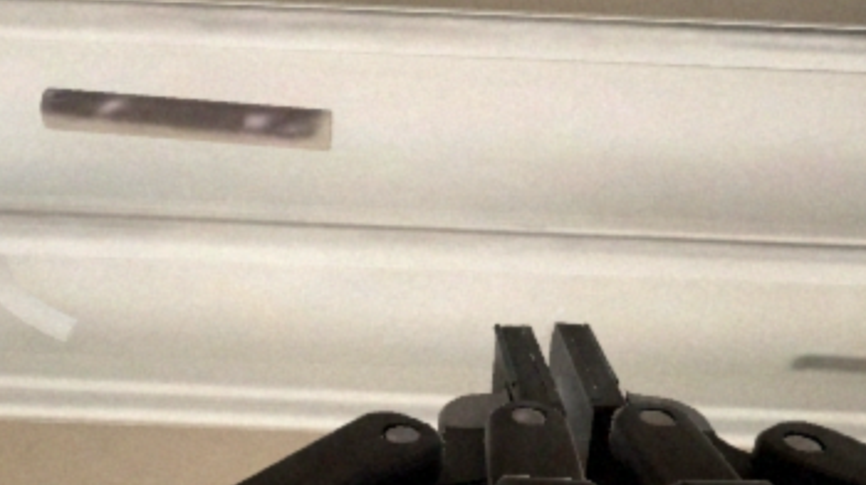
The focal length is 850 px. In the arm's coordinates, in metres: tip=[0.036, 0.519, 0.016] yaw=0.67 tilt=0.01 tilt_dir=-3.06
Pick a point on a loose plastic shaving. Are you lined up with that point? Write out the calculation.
Loose plastic shaving: pixel (3, 273)
Spot straight below the gripper: (508, 292)
Gap right in the image: about -0.123 m
Gap up in the image: about 0.001 m
Image right, in the arm's axes = (cos(yaw), sin(yaw)) = (cos(0.67), sin(0.67)) = (0.784, 0.621)
Image up, in the arm's axes = (-sin(yaw), cos(yaw)) = (-0.621, 0.784)
Move = gap right * image right + gap up * image up = -0.123 * (0.784, 0.621) + 0.001 * (-0.621, 0.784) = (-0.097, -0.076) m
New position = tip + move = (0.036, 0.519) + (-0.097, -0.076) = (-0.061, 0.443) m
Length of the move = sqrt((-0.097)^2 + (-0.076)^2) = 0.123 m
Lined up (within 0.02 m)? 0.123 >= 0.02, so no
